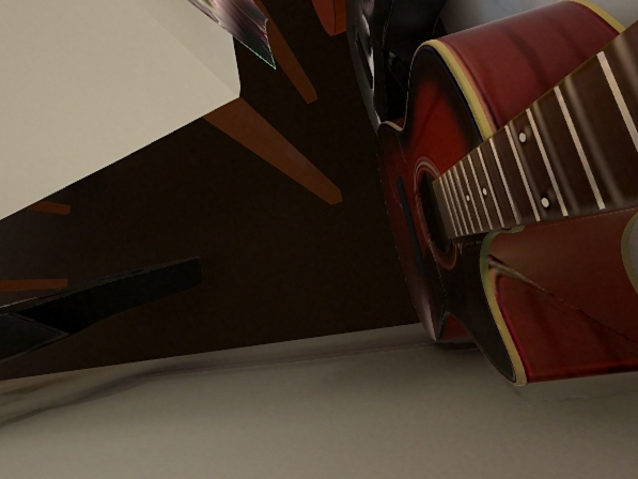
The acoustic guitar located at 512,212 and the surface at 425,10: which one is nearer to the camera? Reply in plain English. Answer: The acoustic guitar located at 512,212 is in front.
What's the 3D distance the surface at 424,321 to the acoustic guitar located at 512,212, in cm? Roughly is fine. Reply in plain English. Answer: Around 43 centimetres, point to point.
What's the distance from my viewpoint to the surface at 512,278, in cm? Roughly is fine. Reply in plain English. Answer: Looks like 24 centimetres.
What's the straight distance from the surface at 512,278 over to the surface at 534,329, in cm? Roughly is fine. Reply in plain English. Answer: It comes to 4 centimetres.
